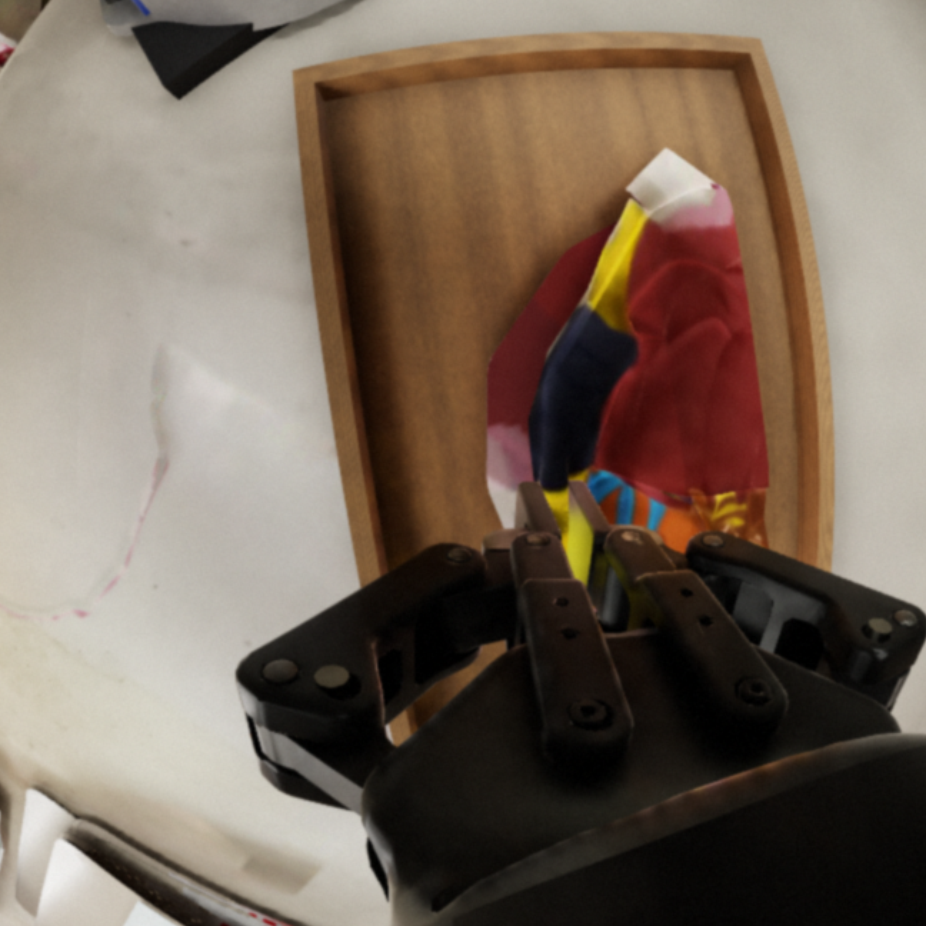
1. how far r the fingers from the wooden tray wall located at (793, 249)
(in centimeters) Leave out the unit.
14.0
